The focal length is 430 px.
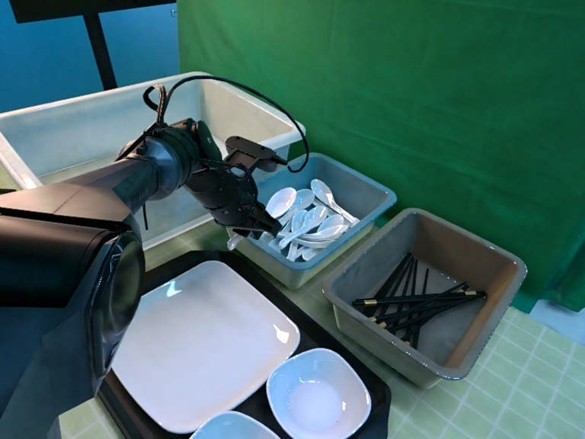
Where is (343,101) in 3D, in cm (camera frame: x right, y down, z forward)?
(10.2, -23.7, 86.7)

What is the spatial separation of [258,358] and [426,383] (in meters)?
0.241

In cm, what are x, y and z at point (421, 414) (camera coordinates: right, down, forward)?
(17.8, 26.9, 59.1)

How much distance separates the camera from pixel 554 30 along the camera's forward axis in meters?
0.580

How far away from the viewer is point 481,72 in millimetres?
664

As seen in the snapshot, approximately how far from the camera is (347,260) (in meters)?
0.685

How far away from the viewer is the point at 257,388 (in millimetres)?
575

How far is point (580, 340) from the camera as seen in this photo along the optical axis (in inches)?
28.22

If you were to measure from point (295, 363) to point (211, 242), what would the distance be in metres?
0.314

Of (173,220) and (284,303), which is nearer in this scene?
(284,303)

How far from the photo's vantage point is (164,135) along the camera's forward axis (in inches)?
15.28

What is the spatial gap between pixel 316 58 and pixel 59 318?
0.777 meters

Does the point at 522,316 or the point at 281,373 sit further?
the point at 522,316

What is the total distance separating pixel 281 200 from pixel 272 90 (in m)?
0.377

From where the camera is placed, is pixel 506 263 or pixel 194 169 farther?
pixel 506 263

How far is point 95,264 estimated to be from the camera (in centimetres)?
21.3

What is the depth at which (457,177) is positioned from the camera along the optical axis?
76.8 centimetres
